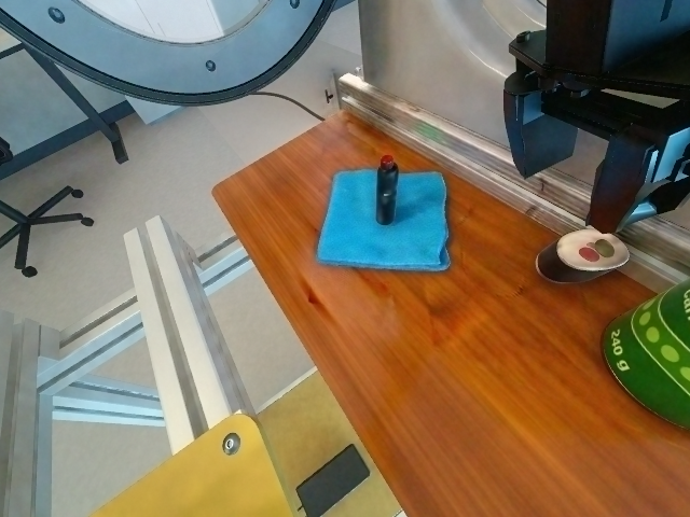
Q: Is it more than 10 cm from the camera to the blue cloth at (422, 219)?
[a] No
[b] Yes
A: b
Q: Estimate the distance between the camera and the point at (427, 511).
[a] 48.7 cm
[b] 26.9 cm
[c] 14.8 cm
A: c
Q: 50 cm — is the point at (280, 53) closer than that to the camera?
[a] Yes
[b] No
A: a
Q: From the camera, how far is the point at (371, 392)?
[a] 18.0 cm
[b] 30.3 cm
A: a
